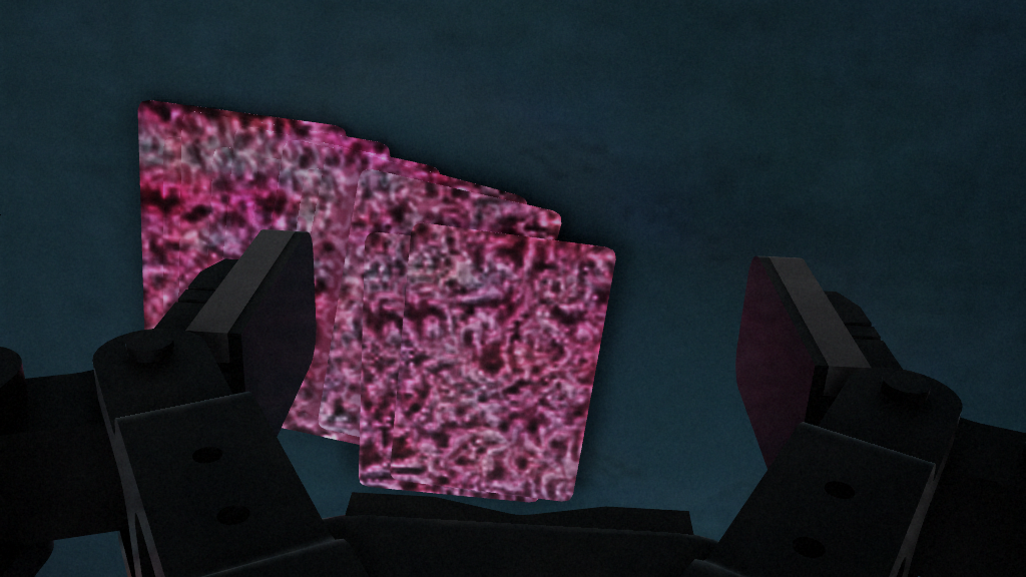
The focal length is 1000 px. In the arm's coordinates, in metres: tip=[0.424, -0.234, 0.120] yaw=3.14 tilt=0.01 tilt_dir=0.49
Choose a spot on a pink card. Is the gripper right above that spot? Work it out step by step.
Pink card: pixel (484, 424)
Where the gripper would land: (541, 102)
Offset right in the image ≈ -0.012 m
Offset up in the image ≈ -0.095 m
Image right, in the arm's axes = (cos(yaw), sin(yaw)) = (cos(3.14), sin(3.14)) = (-1.000, 0.002)
Image up, in the arm's axes = (-sin(yaw), cos(yaw)) = (-0.002, -1.000)
Move = offset right × image right + offset up × image up = -0.012 × (-1.000, 0.002) + (-0.095) × (-0.002, -1.000) = (0.012, 0.095) m
Target = tip + move = (0.424, -0.234) + (0.012, 0.095) = (0.436, -0.139) m
Length of the move = √(0.012² + 0.095²) = 0.096 m
Lined up (within 0.02 m)? 0.096 ≥ 0.02, so no
